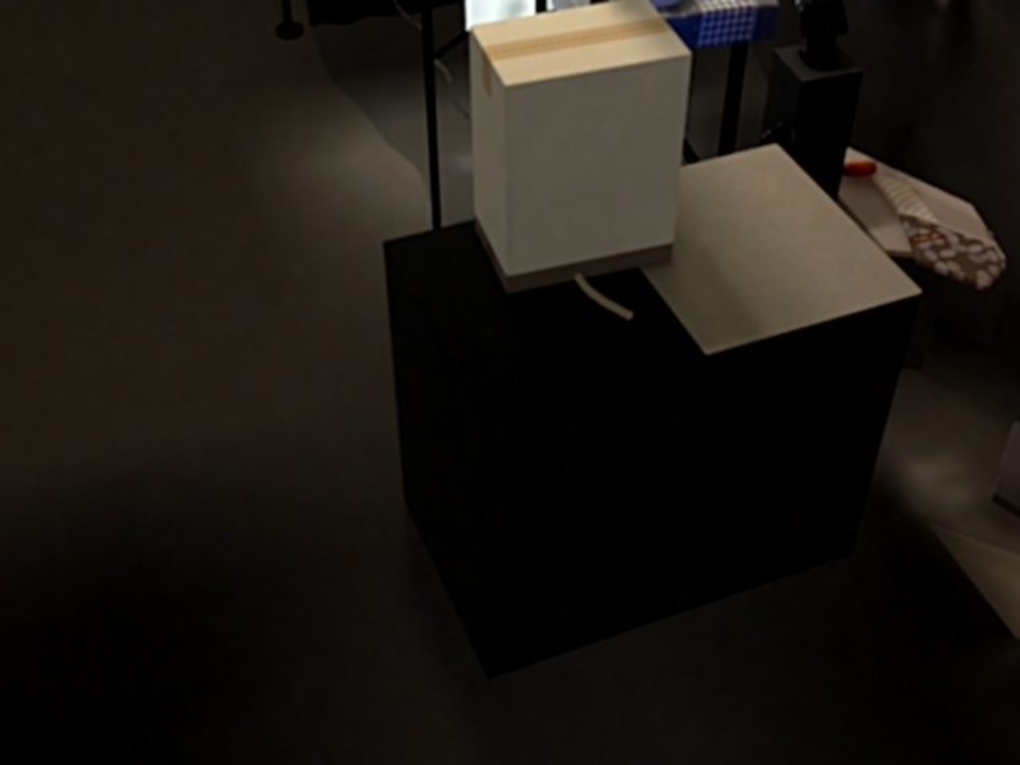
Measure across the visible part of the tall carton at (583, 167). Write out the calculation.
True size: about 45.8 cm
Opposite edges: (579, 6), (587, 277)
Size in pixels = sqrt((587 - 579)^2 + (277 - 6)^2) = 271 px
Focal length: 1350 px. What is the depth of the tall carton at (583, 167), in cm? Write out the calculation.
Depth = focal length * true size / size in pixels = 1350 * 45.8 / 271 = 228.2 cm
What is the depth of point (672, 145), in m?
2.250
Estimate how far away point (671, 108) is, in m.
2.198
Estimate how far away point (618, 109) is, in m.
2.167
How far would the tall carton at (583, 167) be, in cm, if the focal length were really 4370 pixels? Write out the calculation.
Depth = focal length * true size / size in pixels = 4370 * 45.8 / 271 = 738.5 cm
